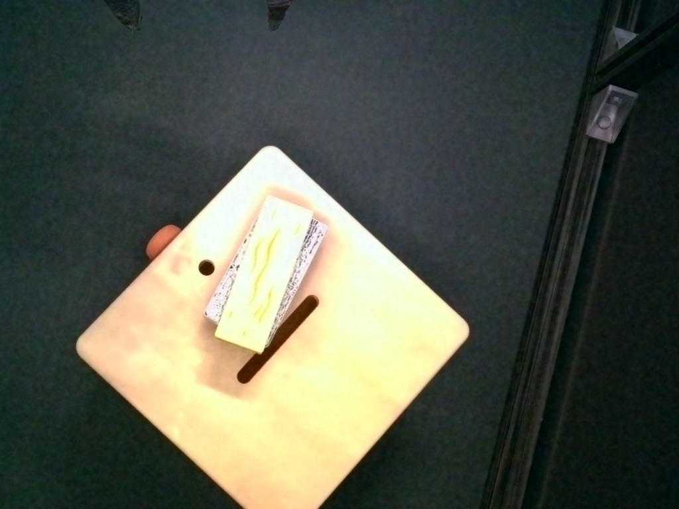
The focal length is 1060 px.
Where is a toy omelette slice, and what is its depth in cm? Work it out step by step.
Pixel: (248, 291)
Endpoints: (237, 346), (290, 202)
Size in the image = √((290 − 237)² + (346 − 202)²) = 153 px
True size ≈ 7.6 cm
Distance = focal length × true size / size in the image = 1060 × 7.6 / 153 = 52.7 cm
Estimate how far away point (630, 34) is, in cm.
69.5
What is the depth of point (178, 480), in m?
0.643
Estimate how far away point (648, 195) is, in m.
0.608
